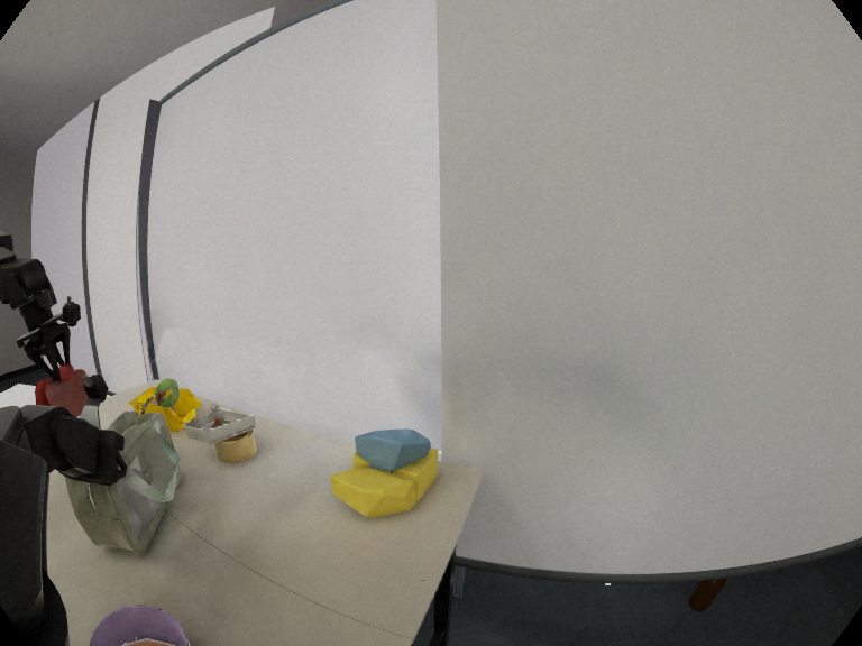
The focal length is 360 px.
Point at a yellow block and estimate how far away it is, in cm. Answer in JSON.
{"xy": [427, 467], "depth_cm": 58.7}
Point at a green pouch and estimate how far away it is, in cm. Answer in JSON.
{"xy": [102, 513], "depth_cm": 29.2}
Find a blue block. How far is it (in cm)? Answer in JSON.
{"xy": [384, 445], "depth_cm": 55.1}
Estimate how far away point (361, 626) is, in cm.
31.0
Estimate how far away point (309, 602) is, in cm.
33.6
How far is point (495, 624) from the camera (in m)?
0.89
